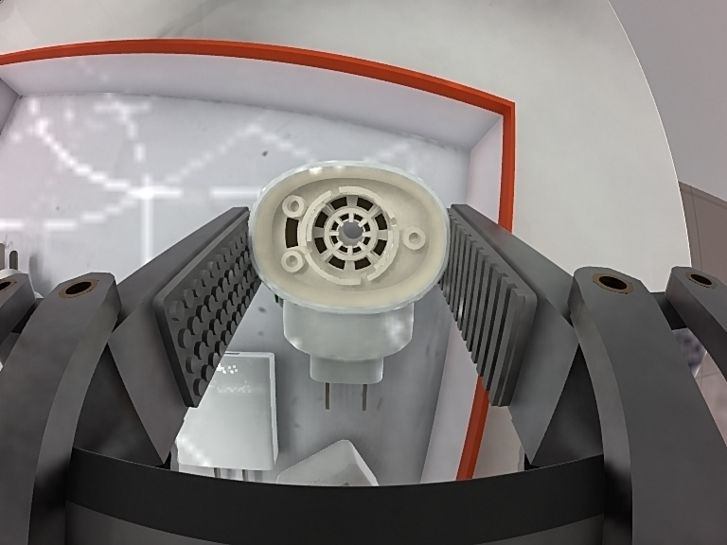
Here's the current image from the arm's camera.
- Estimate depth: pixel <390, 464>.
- 6.2 in.
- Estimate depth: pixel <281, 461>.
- 5.9 in.
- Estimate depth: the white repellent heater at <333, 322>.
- 3.8 in.
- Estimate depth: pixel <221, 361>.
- 5.2 in.
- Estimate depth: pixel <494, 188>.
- 5.8 in.
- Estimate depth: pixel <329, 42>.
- 7.3 in.
